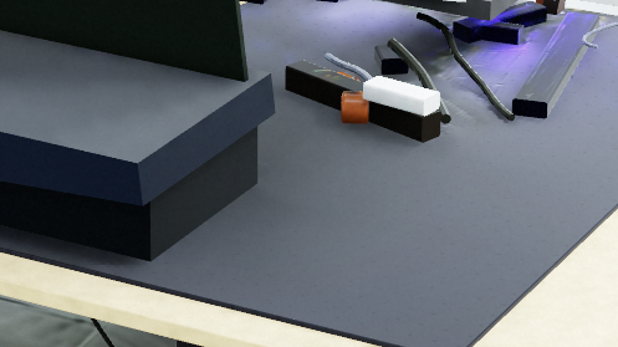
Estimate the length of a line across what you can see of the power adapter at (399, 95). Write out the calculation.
True size ≈ 8.7 cm
Endpoints: (363, 85), (438, 106)
Size in pixels = √((438 − 363)² + (106 − 85)²) = 78 px
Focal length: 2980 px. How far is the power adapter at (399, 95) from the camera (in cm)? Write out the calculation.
Depth = focal length × true size / size in pixels = 2980 × 8.7 / 78 = 332.4 cm
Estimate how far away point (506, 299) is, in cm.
288.0
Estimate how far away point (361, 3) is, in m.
3.64
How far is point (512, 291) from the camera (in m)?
2.90
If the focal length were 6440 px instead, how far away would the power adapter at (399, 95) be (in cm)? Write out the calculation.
Depth = focal length × true size / size in pixels = 6440 × 8.7 / 78 = 718.3 cm
